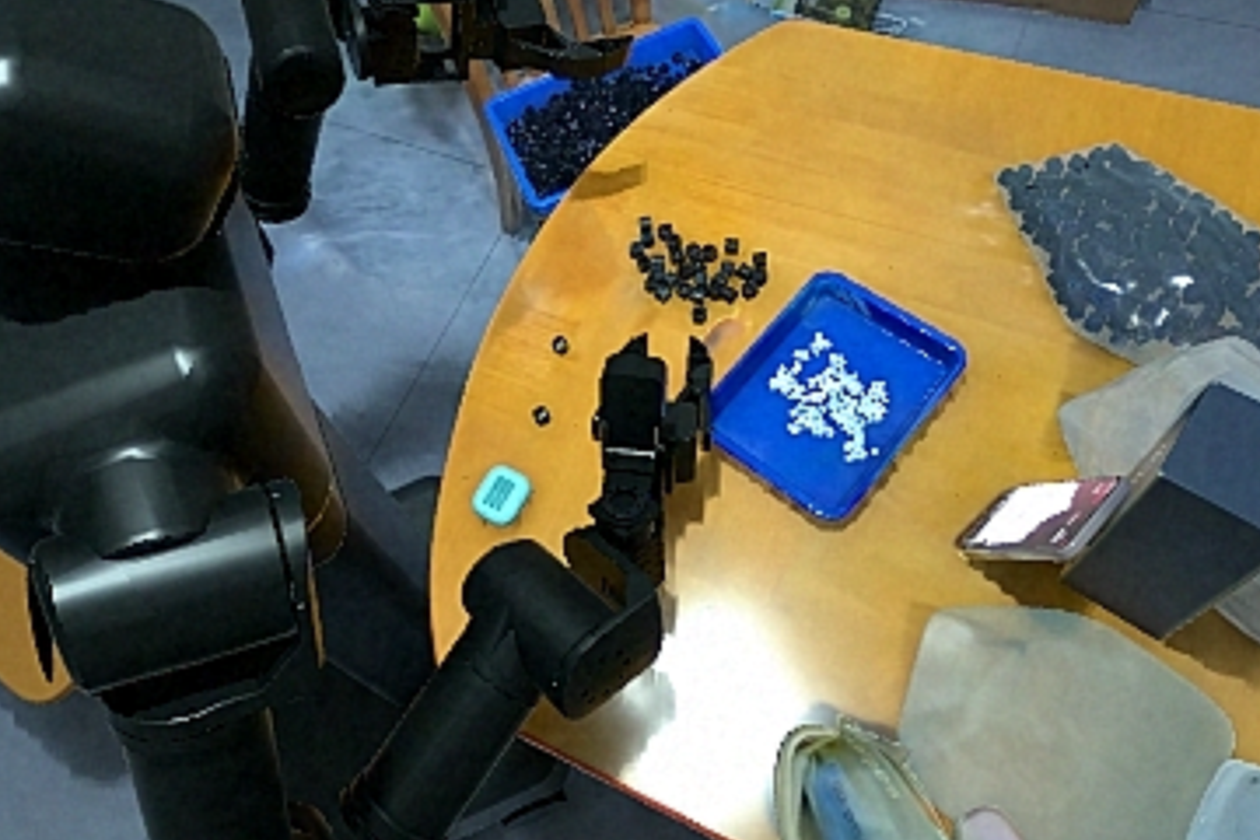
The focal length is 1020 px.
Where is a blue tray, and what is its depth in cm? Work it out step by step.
Position in the image: (873, 344)
Endpoints: (763, 334), (902, 444)
Size in the image = sqrt((902 - 763)**2 + (444 - 334)**2) = 177 px
Physical size ~ 16.2 cm
Distance = focal length * physical size / size in the image = 1020 * 16.2 / 177 = 93.4 cm
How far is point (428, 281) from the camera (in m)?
2.040
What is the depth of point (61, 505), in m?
0.555
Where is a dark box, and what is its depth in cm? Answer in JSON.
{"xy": [1202, 491], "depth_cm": 63.0}
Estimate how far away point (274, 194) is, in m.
1.019
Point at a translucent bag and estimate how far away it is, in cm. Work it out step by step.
Position in the image: (1093, 705)
Endpoints: (1015, 824), (1108, 626)
Size in the image = sqrt((1108 - 1015)**2 + (824 - 626)**2) = 219 px
Physical size ~ 17.0 cm
Distance = focal length * physical size / size in the image = 1020 * 17.0 / 219 = 79.2 cm
